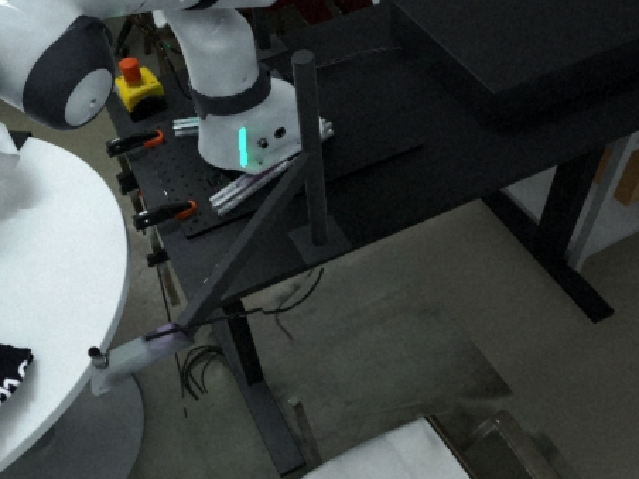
depth from camera for the spot at (147,462)
Use m. Roughly is fine. approximately 1.7 m
depth from camera for the yellow emergency stop box located at (151,93)
Use m. Roughly is fine. approximately 1.3 m
depth from camera for the spot at (41,383)
Use m. Roughly is fine. approximately 1.0 m
depth from camera for the spot at (388,110)
Use m. Roughly is fine. approximately 1.2 m
depth from camera for the spot at (190,331)
Use m. Roughly is fine. approximately 0.7 m
depth from camera for the spot at (34,214)
Use m. Roughly is fine. approximately 1.3 m
